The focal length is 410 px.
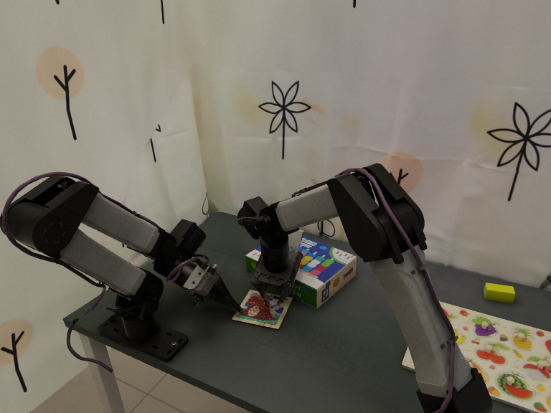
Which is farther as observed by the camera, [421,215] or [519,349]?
[519,349]

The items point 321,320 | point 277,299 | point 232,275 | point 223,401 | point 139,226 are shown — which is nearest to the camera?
point 139,226

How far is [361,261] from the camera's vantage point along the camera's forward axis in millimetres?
1093

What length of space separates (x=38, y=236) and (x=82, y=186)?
95 mm

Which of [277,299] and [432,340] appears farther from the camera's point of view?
[277,299]

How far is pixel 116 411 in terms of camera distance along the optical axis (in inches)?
41.41

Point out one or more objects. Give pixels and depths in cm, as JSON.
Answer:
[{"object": "red white fruit", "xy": [538, 370], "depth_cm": 74.4}, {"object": "yellow block", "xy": [507, 296], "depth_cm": 91.4}, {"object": "grapes", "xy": [482, 325], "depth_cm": 84.0}, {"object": "fruit peg puzzle board", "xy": [503, 334], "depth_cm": 82.7}, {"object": "watermelon", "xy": [509, 382], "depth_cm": 71.3}, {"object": "cherries", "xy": [491, 352], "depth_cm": 78.6}]

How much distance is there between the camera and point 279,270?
870 mm

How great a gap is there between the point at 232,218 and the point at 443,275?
65.8cm

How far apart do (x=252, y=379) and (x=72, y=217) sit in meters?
0.426

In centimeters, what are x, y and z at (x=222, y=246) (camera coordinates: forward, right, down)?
(118.9, -15.3, 11.6)

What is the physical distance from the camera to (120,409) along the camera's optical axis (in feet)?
3.485

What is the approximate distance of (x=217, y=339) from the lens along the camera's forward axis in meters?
0.854

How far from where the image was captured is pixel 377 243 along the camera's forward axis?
53.2 cm

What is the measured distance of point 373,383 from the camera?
2.427ft

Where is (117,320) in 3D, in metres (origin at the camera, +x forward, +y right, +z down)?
(0.902, -0.348, 0.250)

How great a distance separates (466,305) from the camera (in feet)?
3.014

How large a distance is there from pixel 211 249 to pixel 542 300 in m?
0.830
